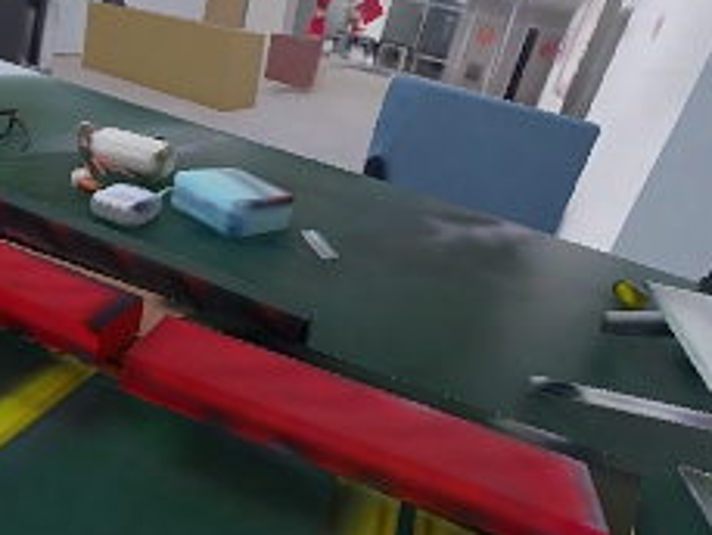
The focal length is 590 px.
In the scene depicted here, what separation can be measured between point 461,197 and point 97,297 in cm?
120.3

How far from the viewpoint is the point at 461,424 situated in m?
0.289

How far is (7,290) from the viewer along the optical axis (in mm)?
268

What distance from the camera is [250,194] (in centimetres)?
54.4

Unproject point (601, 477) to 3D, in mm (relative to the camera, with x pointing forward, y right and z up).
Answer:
(329, 118, -109)

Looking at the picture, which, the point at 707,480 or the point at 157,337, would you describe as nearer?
the point at 157,337

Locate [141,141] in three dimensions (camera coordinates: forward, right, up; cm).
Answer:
(61.2, -24.5, 13.7)

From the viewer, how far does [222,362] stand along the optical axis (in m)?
0.272

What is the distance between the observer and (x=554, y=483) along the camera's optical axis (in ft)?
0.890

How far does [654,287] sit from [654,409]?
8.0cm

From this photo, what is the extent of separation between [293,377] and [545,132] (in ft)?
4.028

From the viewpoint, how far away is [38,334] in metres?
0.272

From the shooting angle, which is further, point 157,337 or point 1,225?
point 1,225

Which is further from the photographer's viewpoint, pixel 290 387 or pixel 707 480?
pixel 707 480

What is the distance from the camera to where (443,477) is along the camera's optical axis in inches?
10.00

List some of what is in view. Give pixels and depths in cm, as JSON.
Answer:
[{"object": "long red block", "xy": [520, 508], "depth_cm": 25.4}]

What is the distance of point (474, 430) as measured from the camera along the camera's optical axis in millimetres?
288

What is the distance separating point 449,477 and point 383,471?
27 mm
